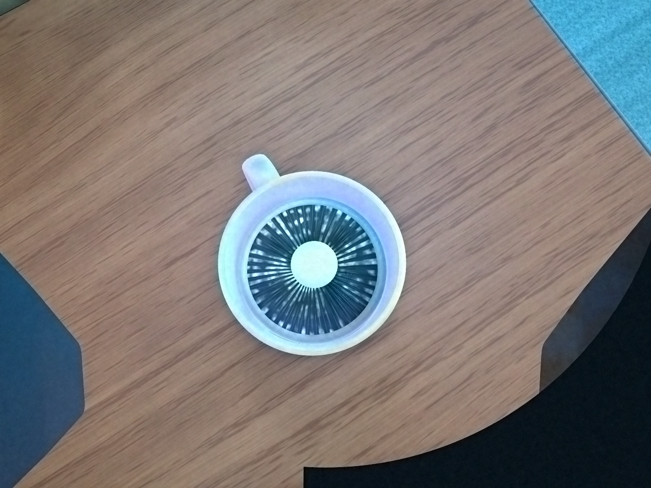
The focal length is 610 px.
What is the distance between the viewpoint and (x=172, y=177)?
0.736ft

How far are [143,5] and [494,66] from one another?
13.9 centimetres

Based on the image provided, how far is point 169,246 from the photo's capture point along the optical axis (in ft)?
0.717

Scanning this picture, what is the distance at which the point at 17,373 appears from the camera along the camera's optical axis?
0.079 metres

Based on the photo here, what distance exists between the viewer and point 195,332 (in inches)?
8.34

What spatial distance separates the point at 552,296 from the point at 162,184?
0.145m

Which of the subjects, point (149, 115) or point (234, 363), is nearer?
point (234, 363)

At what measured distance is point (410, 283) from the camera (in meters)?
0.216

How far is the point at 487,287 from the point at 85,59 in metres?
0.173

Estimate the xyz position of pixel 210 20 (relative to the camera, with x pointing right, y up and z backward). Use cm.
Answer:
(-4.5, 8.7, -23.9)

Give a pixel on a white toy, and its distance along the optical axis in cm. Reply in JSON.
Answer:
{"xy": [331, 275], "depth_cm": 16.7}

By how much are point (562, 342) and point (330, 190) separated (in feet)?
0.342

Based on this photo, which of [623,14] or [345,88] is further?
[623,14]

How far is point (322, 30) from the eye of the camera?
0.238 metres

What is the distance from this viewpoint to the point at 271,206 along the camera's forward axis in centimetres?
18.8

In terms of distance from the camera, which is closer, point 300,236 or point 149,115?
point 300,236

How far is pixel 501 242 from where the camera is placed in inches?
8.64

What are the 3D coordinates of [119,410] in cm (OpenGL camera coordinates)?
(-6.9, -5.6, -20.6)
